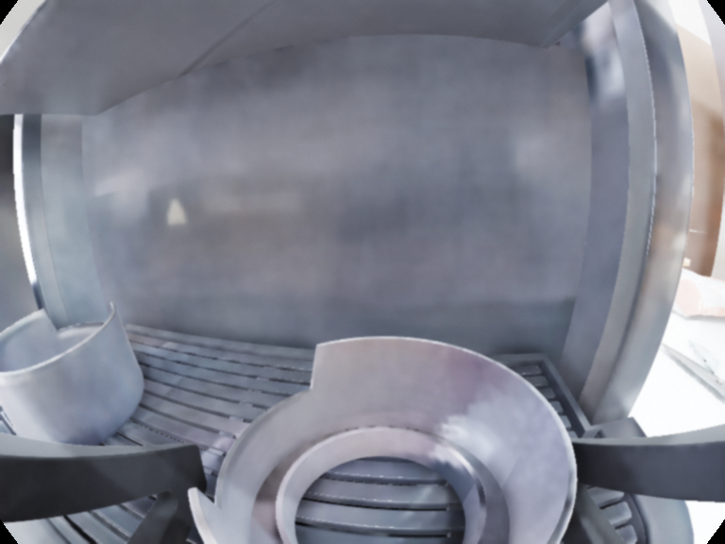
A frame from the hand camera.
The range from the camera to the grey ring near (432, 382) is 7.9 cm.
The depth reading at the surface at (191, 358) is 12.9 cm.
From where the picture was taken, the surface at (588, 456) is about 4.2 cm away.
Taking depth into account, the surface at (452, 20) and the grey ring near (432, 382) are 12.1 cm apart.
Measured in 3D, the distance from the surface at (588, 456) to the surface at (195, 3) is 15.3 cm.
